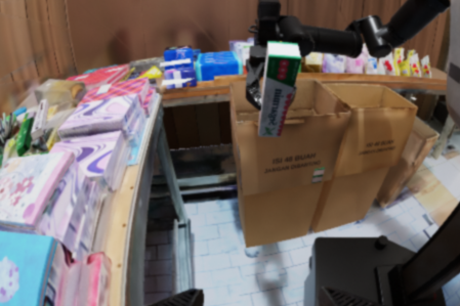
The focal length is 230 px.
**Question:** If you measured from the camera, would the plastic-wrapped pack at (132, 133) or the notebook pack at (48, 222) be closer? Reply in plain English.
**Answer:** The notebook pack is closest.

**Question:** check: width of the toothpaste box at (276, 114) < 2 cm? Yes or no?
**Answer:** No.

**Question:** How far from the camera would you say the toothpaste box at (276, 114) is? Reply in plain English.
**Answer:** 38.0 cm, roughly.

